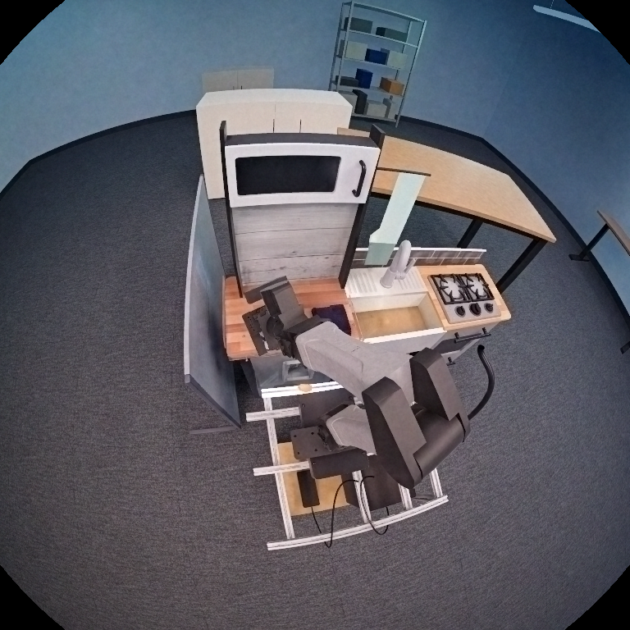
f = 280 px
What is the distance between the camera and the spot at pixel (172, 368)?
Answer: 121.0 cm.
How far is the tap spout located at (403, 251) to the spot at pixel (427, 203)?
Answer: 45.9 cm.
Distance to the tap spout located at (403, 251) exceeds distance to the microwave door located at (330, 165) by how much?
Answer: 21.0 cm.
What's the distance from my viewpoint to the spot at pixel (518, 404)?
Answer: 129.6 cm.
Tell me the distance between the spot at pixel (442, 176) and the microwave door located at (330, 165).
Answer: 88.4 cm.
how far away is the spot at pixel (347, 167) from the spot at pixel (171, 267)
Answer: 137.8 cm.
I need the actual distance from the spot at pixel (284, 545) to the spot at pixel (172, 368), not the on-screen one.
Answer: 98.9 cm.
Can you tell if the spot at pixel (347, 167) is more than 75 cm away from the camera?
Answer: No.
